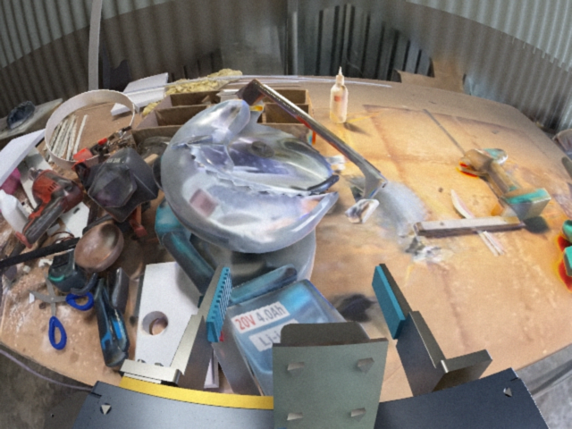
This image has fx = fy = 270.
<question>lateral delta fingertips to the brown oval disc at <100, 243>
Answer in millimeters.</question>
<answer>273 to the left</answer>
<question>How far from the tips of my gripper is the circular saw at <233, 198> (millimeters)?</question>
<answer>109</answer>
<question>Euclidean distance, fingertips → the point at <233, 141> (millimeters)?</question>
<answer>204</answer>
